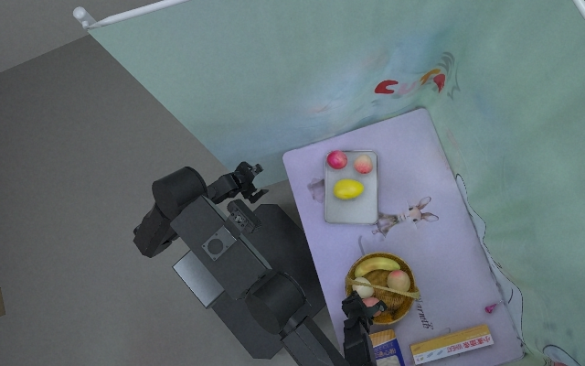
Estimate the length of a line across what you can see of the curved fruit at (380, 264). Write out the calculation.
Actual span: about 15.4 cm
Edge pixels: (355, 269), (396, 261)
Span in pixels = sqrt((396 - 355)^2 + (269 - 261)^2) = 42 px
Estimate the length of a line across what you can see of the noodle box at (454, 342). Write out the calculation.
Actual span: about 28.1 cm
Edge pixels: (412, 354), (489, 333)
Span in pixels = sqrt((489 - 412)^2 + (354 - 333)^2) = 80 px
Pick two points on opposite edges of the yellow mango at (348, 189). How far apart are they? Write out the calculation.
Actual span: about 11.5 cm
Edge pixels: (333, 189), (363, 189)
Span in pixels = 363 - 333 = 30 px
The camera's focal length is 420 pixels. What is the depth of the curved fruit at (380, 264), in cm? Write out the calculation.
Distance from the camera = focal length * actual span / span in pixels = 420 * 15.4 / 42 = 154.0 cm
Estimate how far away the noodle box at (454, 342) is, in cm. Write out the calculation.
Distance from the camera = focal length * actual span / span in pixels = 420 * 28.1 / 80 = 147.5 cm
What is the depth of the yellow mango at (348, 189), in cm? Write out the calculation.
Distance from the camera = focal length * actual span / span in pixels = 420 * 11.5 / 30 = 161.0 cm
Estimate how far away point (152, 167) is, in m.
2.62
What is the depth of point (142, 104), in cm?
272.6
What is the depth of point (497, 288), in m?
1.54
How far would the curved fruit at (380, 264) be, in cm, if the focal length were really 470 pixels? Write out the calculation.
Distance from the camera = focal length * actual span / span in pixels = 470 * 15.4 / 42 = 172.3 cm
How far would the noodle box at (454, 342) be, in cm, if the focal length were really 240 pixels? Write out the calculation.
Distance from the camera = focal length * actual span / span in pixels = 240 * 28.1 / 80 = 84.3 cm
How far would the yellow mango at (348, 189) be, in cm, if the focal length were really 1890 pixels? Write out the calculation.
Distance from the camera = focal length * actual span / span in pixels = 1890 * 11.5 / 30 = 724.5 cm
